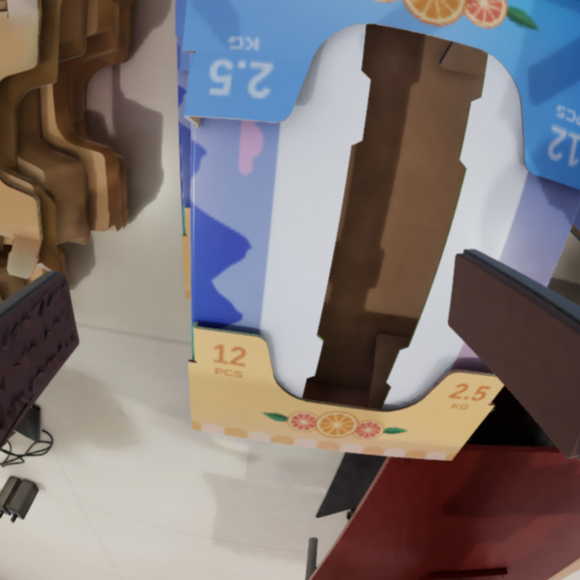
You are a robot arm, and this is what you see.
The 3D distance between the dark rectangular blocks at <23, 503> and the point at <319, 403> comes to 120.4 cm.
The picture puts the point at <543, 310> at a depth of 6.3 cm.
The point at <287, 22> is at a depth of 17.8 cm.
